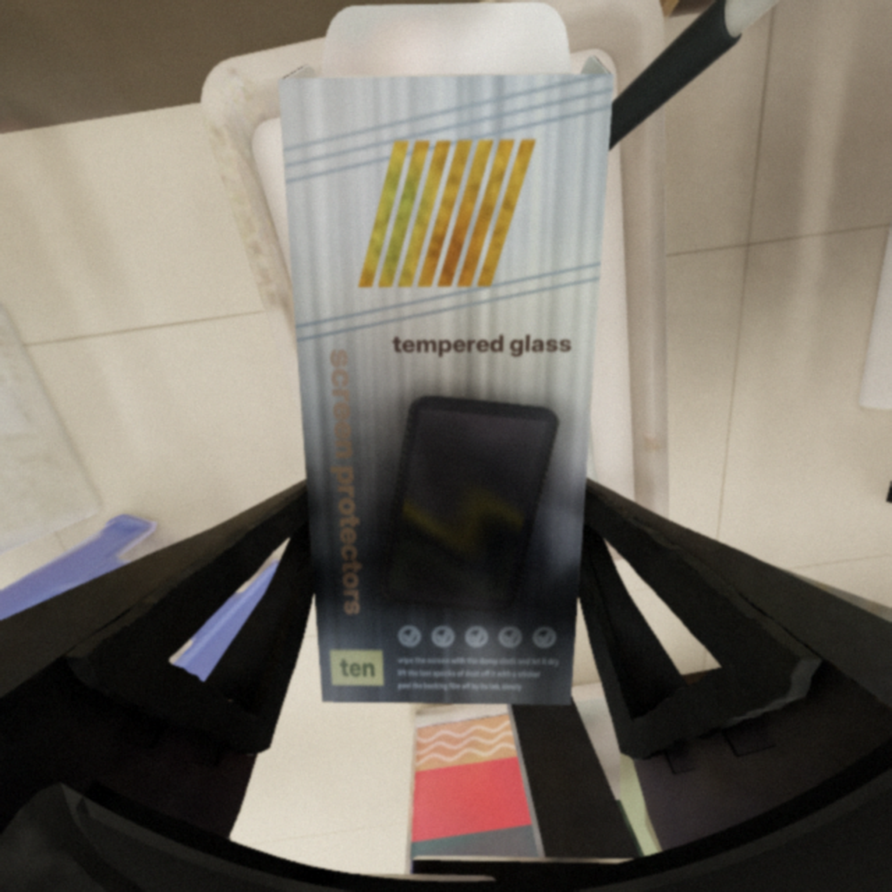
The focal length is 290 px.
Ignoring sideways offset, the spot at pixel (436, 319) is ahead of the fingertips along the gripper's axis by 1 centimetre.
Of the spot at pixel (349, 123) and the spot at pixel (460, 276), the one the claw is nearest to is the spot at pixel (460, 276).
